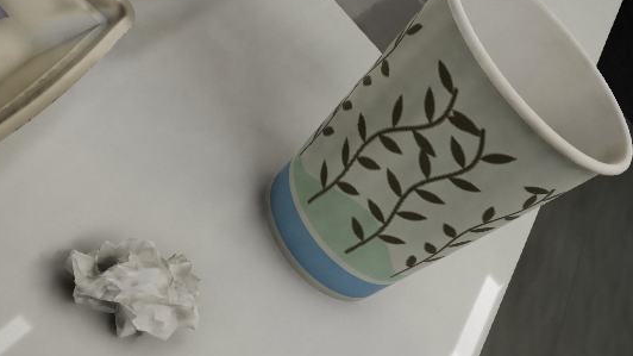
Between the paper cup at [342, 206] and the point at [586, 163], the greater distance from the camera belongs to the paper cup at [342, 206].
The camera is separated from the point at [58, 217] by 26.9 centimeters.
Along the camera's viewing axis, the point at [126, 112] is 31.7 centimeters out.
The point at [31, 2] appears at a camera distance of 28.8 centimeters.
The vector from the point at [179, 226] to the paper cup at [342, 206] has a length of 5.6 centimeters.
